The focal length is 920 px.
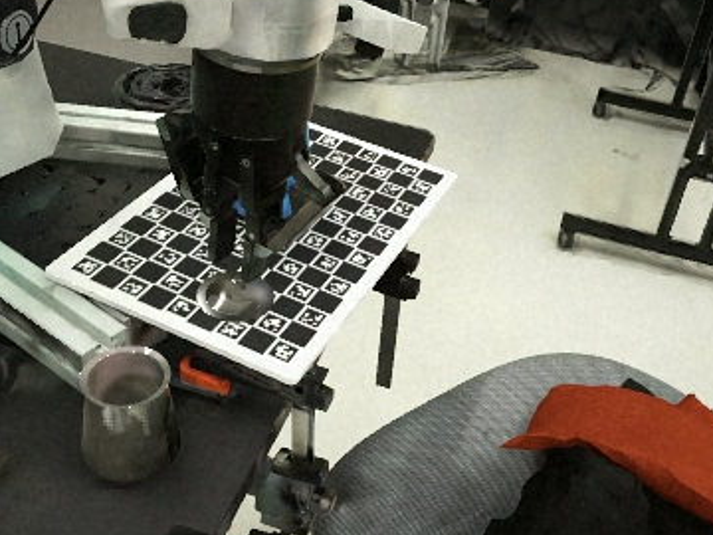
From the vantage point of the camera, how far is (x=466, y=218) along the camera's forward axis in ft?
7.422

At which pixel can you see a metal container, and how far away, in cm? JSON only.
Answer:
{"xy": [139, 415], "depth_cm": 56.4}

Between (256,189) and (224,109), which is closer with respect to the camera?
(224,109)

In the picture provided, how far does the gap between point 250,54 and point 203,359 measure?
0.238 meters

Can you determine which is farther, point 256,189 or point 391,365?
point 391,365

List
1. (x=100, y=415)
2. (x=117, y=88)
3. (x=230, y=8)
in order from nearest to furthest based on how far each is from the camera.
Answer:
(x=230, y=8)
(x=100, y=415)
(x=117, y=88)

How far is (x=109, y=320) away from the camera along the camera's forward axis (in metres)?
0.636

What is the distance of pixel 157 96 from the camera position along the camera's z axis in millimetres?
943

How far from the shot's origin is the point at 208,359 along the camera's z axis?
2.112 ft

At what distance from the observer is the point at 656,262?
218.6cm

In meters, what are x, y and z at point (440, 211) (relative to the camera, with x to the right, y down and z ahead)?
(0.210, -0.141, 2.280)

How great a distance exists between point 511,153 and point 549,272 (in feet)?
1.762

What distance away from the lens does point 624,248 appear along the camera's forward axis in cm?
222.0

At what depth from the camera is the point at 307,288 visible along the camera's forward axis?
2.221ft

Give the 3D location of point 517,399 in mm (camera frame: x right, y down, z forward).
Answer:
(176, 143, 1002)

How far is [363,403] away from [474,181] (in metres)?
0.875

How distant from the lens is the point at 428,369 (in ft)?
5.993

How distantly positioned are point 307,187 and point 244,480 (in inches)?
7.73

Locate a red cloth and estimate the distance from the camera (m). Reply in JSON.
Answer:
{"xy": [694, 466], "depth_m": 0.745}
